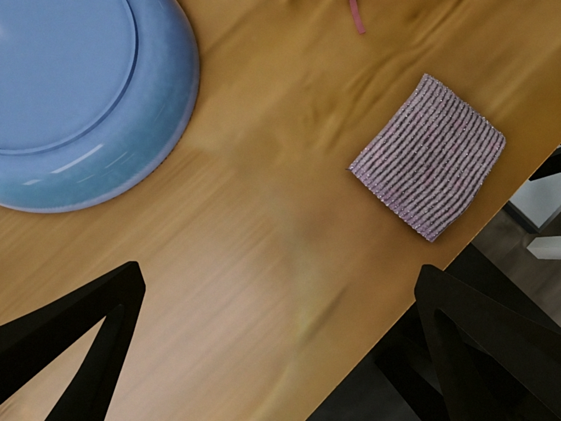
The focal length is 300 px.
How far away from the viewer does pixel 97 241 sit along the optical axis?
26.0 cm

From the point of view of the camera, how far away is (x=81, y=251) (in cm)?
25.9

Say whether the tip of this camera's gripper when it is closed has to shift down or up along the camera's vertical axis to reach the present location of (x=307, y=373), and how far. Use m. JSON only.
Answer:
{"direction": "down", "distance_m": 0.107}

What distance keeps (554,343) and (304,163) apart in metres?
0.22

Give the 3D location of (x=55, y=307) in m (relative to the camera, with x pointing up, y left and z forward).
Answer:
(-0.024, 0.055, 0.074)

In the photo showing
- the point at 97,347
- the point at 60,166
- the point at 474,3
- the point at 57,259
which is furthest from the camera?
the point at 474,3

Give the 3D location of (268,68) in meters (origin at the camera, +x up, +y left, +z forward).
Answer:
(0.130, 0.011, 0.279)

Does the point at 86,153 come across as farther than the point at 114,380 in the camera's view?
Yes

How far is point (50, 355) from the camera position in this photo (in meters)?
0.07

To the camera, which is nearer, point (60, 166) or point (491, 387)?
point (60, 166)

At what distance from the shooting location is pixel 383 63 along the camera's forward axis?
10.95 inches

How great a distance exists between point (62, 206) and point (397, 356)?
676 mm

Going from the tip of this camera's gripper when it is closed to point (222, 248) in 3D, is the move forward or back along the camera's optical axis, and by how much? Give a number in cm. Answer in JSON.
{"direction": "forward", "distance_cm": 14.8}

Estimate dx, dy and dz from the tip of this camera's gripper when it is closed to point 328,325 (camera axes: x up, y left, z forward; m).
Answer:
(-0.070, -0.039, 0.138)

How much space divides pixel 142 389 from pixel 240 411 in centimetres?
8.1

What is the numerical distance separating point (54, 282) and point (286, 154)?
0.734ft

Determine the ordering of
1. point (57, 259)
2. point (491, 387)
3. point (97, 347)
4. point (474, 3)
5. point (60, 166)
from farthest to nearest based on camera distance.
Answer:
point (491, 387) > point (474, 3) > point (57, 259) > point (60, 166) > point (97, 347)

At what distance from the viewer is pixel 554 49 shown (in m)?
0.28

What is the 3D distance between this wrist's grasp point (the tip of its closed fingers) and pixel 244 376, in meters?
0.17

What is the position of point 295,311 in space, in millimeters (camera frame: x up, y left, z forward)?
(-82, -12, 250)

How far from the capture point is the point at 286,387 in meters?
0.24

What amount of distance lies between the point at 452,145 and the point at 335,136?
0.09m

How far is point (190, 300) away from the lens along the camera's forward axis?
252 mm

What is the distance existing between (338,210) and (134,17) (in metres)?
0.23

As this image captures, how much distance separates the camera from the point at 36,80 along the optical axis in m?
0.24

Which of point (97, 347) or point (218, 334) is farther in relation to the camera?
point (218, 334)

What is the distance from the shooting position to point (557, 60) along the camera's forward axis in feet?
0.91
